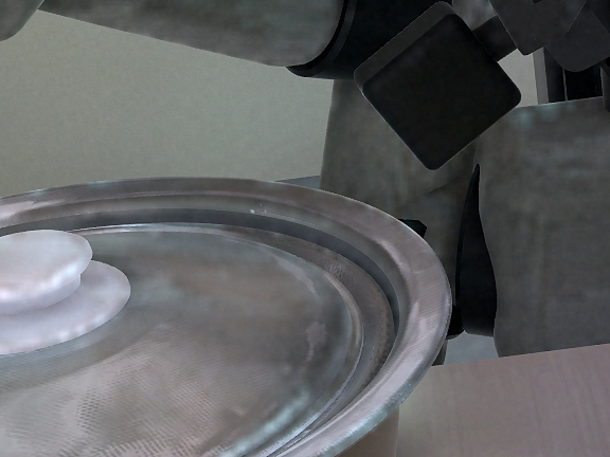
What is the depth value of the spot at 149,249?
Answer:
64.1 cm.
Checking: how far is the spot at 43,295 from my camera right now?
Answer:
Maybe 58.3 cm.
Find the depth of the spot at 466,169.
Answer:
95.5 cm or so.
Please identify which of the spot at 562,0 and the spot at 361,37 is nearest the camera.
Answer:
That's the spot at 562,0.
Has the spot at 186,247 got more than 100 cm of space between it and the camera?
Answer:
No
